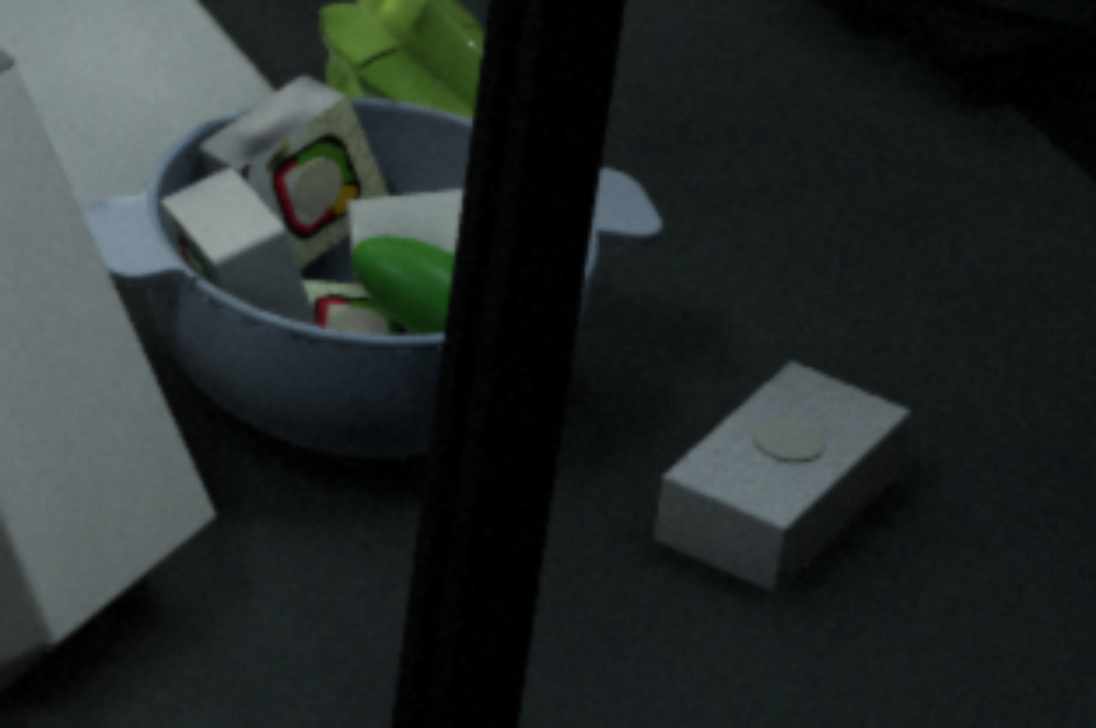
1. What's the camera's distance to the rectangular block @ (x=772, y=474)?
The rectangular block @ (x=772, y=474) sits about 1.61 metres away.
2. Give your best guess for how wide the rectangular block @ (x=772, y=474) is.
Somewhere near 0.04 metres.
